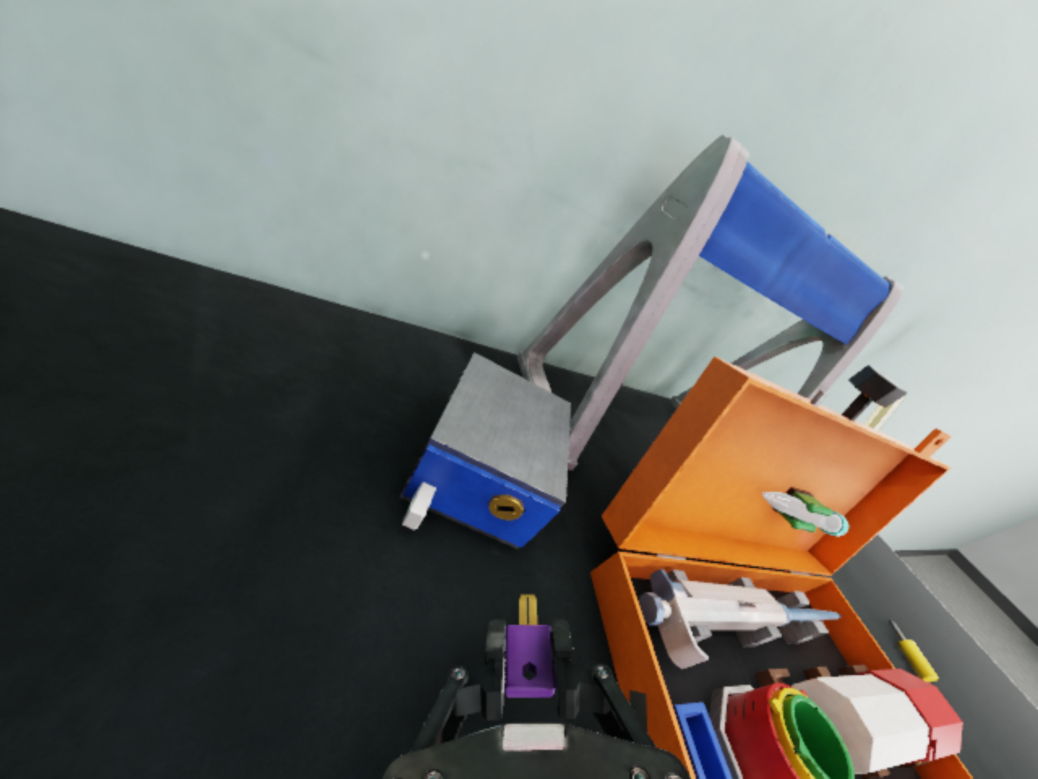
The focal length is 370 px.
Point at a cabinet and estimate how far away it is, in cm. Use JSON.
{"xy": [490, 474], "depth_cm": 22.1}
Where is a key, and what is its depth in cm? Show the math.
Position in the image: (523, 643)
Endpoints: (506, 646), (551, 646)
Size in the image = 551 - 506 = 45 px
Actual size ≈ 2.1 cm
Depth = focal length * actual size / size in the image = 370 * 2.1 / 45 = 17.3 cm
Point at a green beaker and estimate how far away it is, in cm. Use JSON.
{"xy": [802, 711], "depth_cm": 22.8}
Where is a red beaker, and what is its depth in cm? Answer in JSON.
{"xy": [753, 710], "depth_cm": 22.3}
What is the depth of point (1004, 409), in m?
0.98
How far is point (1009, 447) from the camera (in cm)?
123.9
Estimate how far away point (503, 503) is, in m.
0.23
